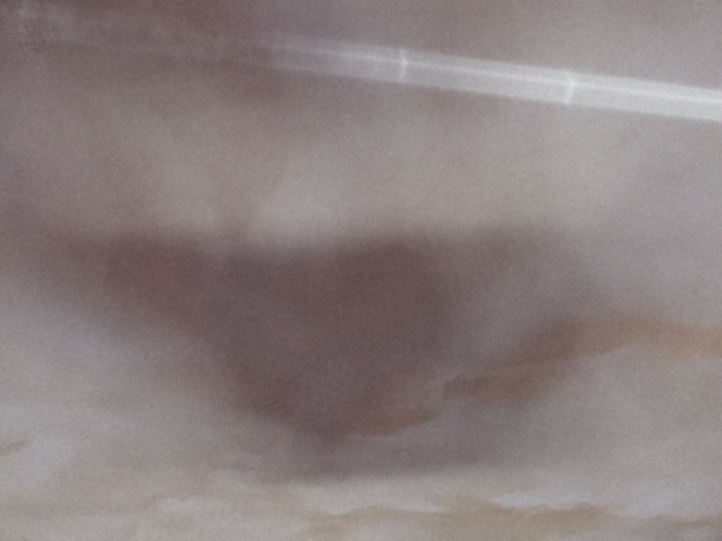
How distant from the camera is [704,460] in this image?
0.129 m

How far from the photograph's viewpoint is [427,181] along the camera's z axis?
0.277ft

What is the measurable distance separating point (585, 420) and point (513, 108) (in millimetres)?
59

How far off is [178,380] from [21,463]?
0.031 m

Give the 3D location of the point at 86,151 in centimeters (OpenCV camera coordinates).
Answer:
(-2.7, -1.2, 8.0)

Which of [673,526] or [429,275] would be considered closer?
[429,275]

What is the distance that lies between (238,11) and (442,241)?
0.035 m

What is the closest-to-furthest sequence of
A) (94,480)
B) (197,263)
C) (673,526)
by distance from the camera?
1. (197,263)
2. (94,480)
3. (673,526)

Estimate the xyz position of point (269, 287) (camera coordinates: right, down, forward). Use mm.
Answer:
(-11, 2, 95)

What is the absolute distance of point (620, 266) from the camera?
0.312ft

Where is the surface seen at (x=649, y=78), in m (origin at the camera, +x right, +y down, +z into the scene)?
(0.028, -0.019, 0.076)

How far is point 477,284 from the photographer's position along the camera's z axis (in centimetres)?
9.6

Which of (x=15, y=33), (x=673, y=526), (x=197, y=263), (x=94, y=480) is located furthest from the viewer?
(x=673, y=526)

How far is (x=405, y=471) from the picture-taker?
12.6 cm

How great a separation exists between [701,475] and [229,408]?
80mm

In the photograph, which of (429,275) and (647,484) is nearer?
(429,275)

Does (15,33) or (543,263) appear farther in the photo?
(543,263)

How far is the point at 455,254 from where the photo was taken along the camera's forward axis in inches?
3.64

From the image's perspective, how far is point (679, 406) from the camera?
117 millimetres

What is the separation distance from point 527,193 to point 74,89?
0.047 metres

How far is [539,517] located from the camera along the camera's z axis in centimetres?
14.0

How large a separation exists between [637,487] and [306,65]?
3.83 inches

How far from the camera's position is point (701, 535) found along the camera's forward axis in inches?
5.87
